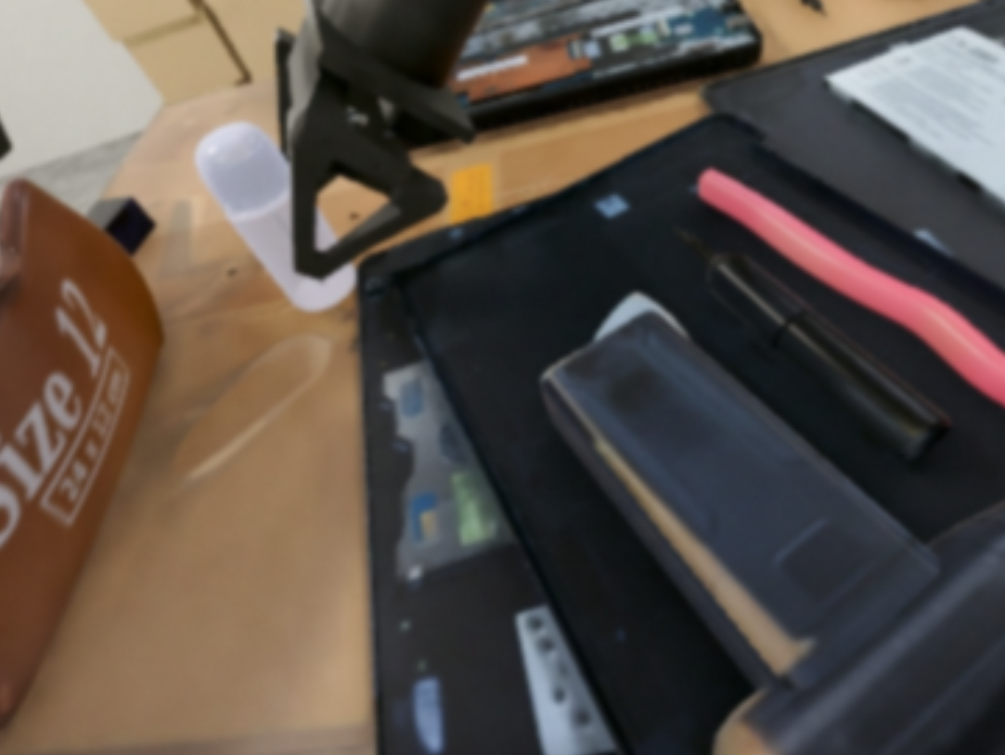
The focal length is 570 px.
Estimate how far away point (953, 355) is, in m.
0.188
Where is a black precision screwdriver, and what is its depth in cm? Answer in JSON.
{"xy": [892, 399], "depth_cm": 17.3}
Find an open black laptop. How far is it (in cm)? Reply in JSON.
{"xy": [661, 34], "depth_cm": 38.7}
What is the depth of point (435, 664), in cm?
18.5
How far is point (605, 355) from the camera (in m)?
0.189
